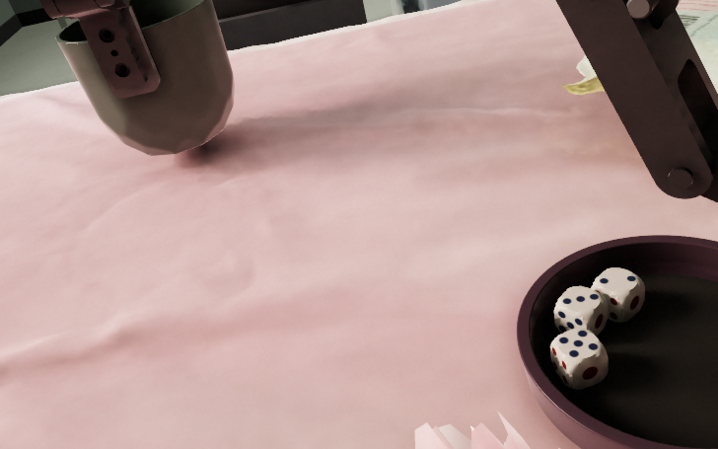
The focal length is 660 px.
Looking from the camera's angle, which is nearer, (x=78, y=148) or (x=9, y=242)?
(x=9, y=242)

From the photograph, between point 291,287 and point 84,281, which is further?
point 84,281

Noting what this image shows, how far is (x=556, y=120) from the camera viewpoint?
1.018 ft

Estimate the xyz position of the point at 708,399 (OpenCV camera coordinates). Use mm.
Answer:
(90, 45, 166)

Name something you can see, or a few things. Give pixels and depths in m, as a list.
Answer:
- white die (578, 348): 0.174 m

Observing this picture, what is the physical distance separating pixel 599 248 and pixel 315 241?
4.47 inches

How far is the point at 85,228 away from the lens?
0.32m

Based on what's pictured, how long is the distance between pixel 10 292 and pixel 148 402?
4.32 inches

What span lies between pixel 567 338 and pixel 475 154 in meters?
0.14

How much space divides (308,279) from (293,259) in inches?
0.76

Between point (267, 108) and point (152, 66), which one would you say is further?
point (267, 108)

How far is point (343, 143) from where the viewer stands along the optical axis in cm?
33.7

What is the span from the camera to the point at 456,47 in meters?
0.41

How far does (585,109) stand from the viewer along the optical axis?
0.31 metres

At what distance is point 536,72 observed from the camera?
360 millimetres

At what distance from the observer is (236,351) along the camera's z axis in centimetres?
22.7

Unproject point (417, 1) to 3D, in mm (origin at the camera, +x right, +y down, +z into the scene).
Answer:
(67, -255, 745)

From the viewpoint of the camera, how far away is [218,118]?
1.110ft
